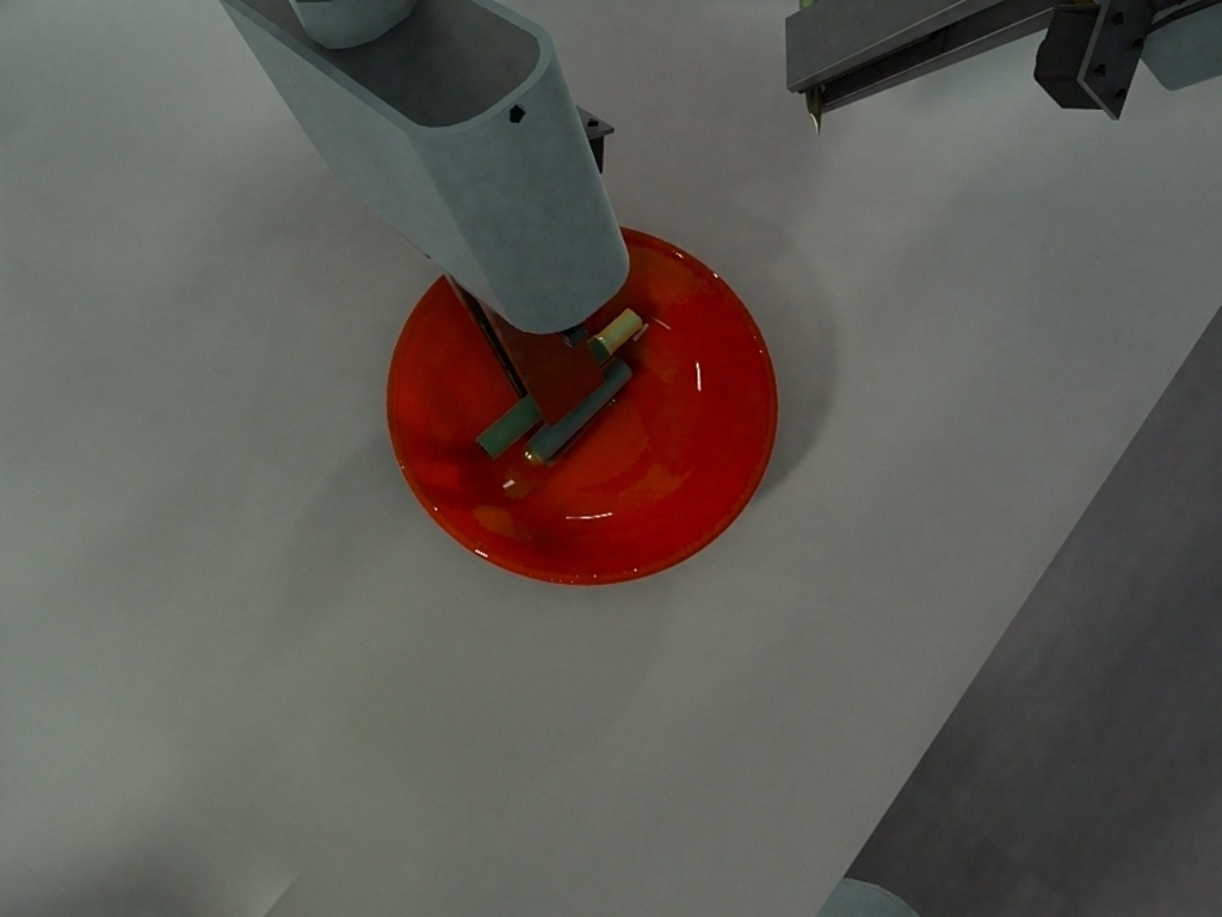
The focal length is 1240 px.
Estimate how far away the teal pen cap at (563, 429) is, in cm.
52.8
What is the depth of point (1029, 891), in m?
1.267
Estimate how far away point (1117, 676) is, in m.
1.333
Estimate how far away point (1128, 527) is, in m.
1.379
